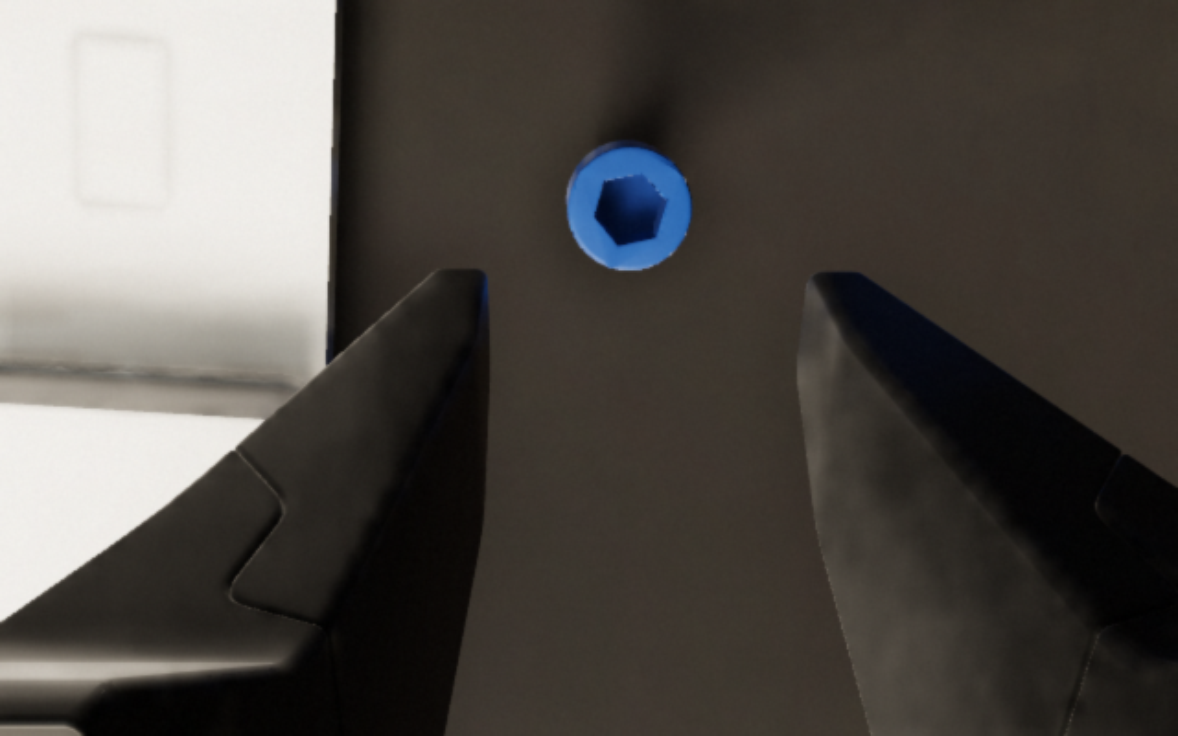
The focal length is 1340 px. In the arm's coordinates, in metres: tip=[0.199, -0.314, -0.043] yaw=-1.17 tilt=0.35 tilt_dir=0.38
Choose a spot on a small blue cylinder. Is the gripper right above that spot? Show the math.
Small blue cylinder: pixel (630, 216)
Where the gripper would land: (613, 235)
Error right in the image ~ 0.001 m
Error up in the image ~ 0.005 m
Image right, in the arm's axes = (cos(yaw), sin(yaw)) = (cos(-1.17), sin(-1.17)) = (0.390, -0.921)
Image up, in the arm's axes = (-sin(yaw), cos(yaw)) = (0.921, 0.390)
Move = error right * image right + error up * image up = 0.001 * (0.390, -0.921) + 0.005 * (0.921, 0.390) = (0.005, 0.001) m
Goal = tip + move = (0.199, -0.314) + (0.005, 0.001) = (0.204, -0.313) m
Length of the move = sqrt(0.005**2 + 0.001**2) = 0.005 m
Lined up (within 0.02 m)? 0.005 < 0.02, so yes
